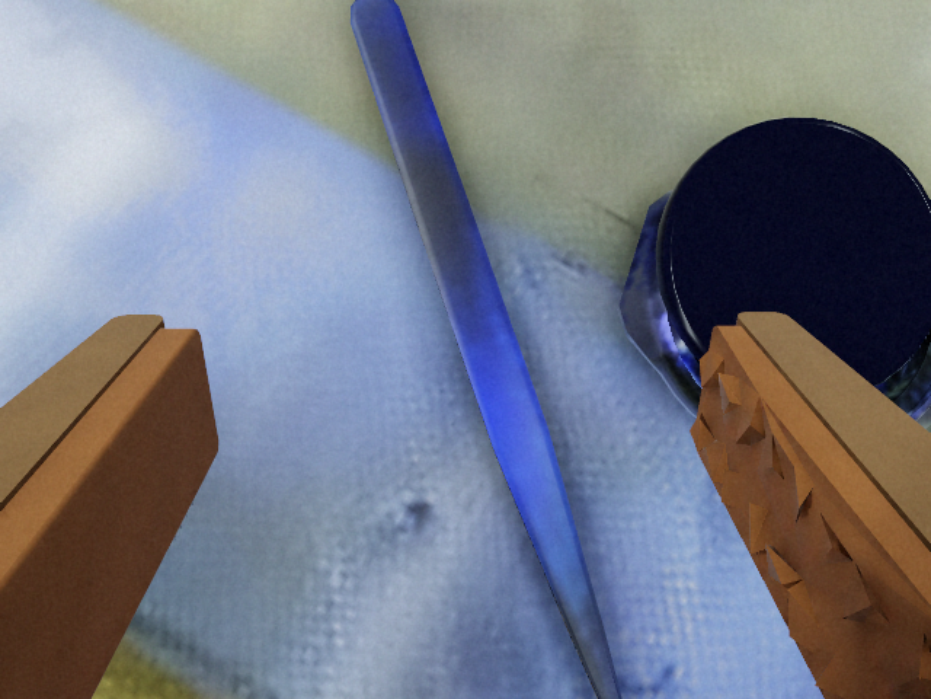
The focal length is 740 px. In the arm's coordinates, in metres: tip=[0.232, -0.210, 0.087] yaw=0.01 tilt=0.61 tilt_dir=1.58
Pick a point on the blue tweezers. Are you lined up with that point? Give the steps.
Blue tweezers: at (544, 511)
Where the gripper would land if it went straight down: (454, 425)
Offset right in the picture ≈ 0.014 m
Offset up in the picture ≈ -0.014 m
Picture right, in the arm's axes = (cos(yaw), sin(yaw)) = (cos(0.01), sin(0.01)) = (1.000, 0.010)
Picture up, in the arm's axes = (-sin(yaw), cos(yaw)) = (-0.010, 1.000)
Move = offset right · picture right + offset up · picture up = 0.014 · (1.000, 0.010) + (-0.014) · (-0.010, 1.000) = (0.014, -0.014) m
Goal = tip + move = (0.232, -0.210) + (0.014, -0.014) = (0.246, -0.224) m
Length of the move = √(0.014² + (-0.014)²) = 0.01980 m
Lined up (within 0.02 m)? 0.01980 < 0.02, so yes
